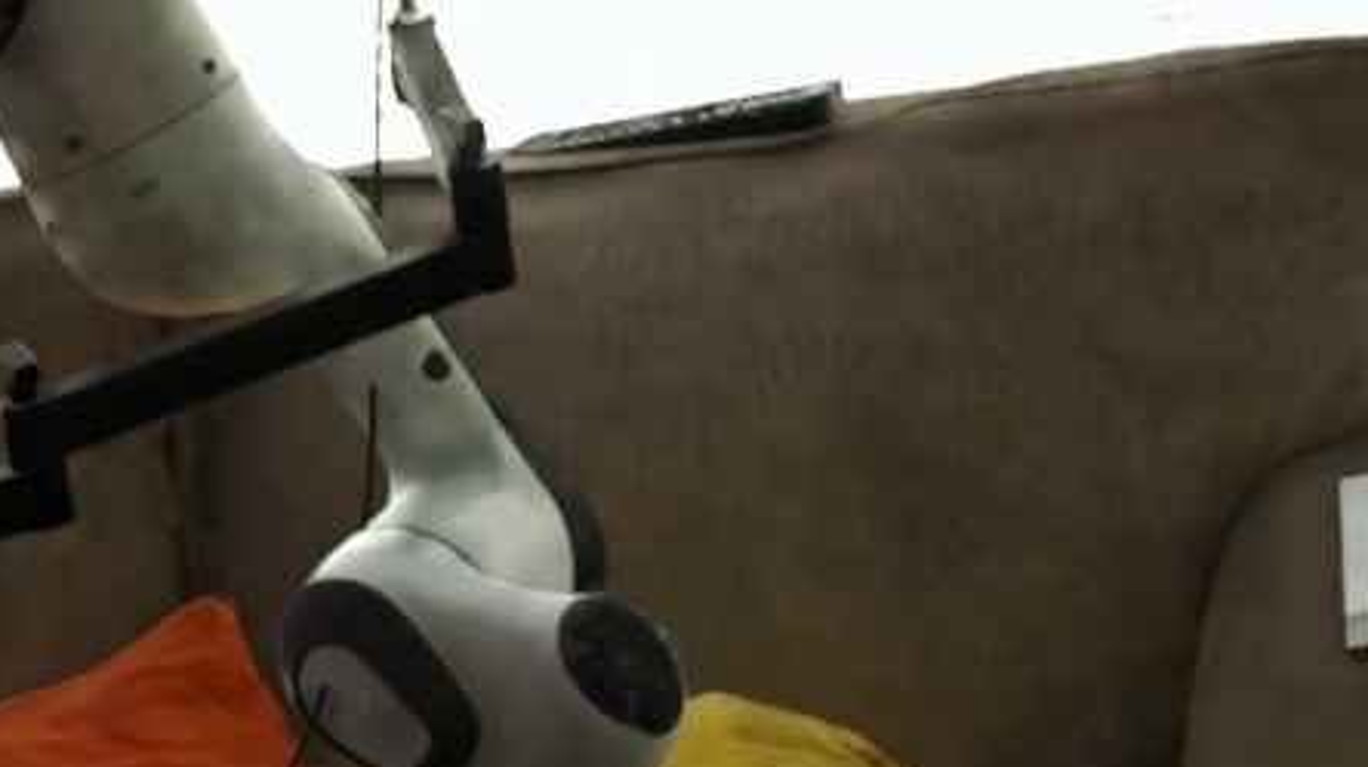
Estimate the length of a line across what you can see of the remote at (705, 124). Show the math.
True size ~ 18.0 cm
Edges: (526, 157), (843, 100)
Apparent size = sqrt((843 - 526)**2 + (157 - 100)**2) = 322 px
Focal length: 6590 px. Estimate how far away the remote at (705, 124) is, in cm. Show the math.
Depth = focal length * true size / apparent size = 6590 * 18.0 / 322 = 368.4 cm
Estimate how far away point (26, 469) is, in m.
2.729
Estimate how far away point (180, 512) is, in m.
3.666
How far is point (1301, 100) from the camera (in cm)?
349.2
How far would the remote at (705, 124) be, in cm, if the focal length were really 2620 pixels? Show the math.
Depth = focal length * true size / apparent size = 2620 * 18.0 / 322 = 146.5 cm
